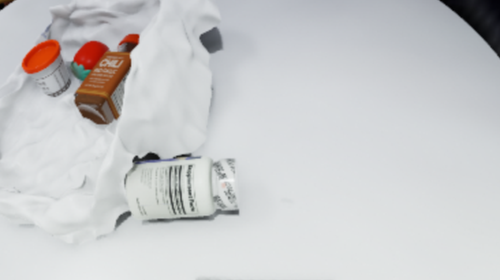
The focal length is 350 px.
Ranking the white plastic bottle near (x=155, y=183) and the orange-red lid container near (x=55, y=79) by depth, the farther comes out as the orange-red lid container.
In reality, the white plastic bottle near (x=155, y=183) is 4.5 centimeters wide.
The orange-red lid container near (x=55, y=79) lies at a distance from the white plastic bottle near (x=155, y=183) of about 22.0 centimeters.
